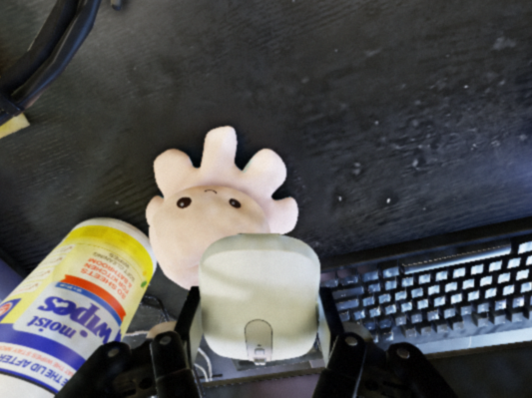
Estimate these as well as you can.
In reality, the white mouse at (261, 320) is 5.6 centimetres wide.
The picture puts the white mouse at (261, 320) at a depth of 14.6 centimetres.
